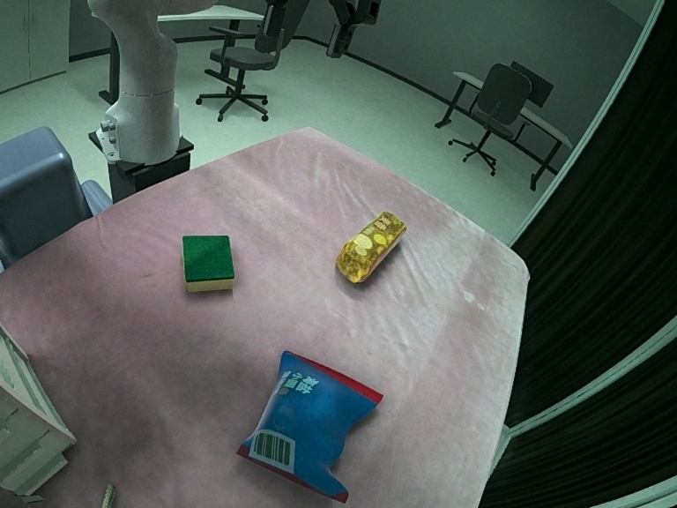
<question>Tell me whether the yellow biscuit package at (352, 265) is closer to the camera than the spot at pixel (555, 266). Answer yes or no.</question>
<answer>Yes</answer>
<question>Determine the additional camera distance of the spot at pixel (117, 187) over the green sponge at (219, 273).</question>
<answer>Close to 19.1cm.</answer>
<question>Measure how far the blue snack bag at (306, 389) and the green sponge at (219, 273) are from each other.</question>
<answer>My estimate is 19.4cm.</answer>
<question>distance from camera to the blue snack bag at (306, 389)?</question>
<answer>It's 32.5cm away.</answer>
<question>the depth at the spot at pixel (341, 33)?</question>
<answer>Depth: 28.5cm.</answer>
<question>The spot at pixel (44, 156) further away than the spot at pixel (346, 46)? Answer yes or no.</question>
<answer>Yes</answer>
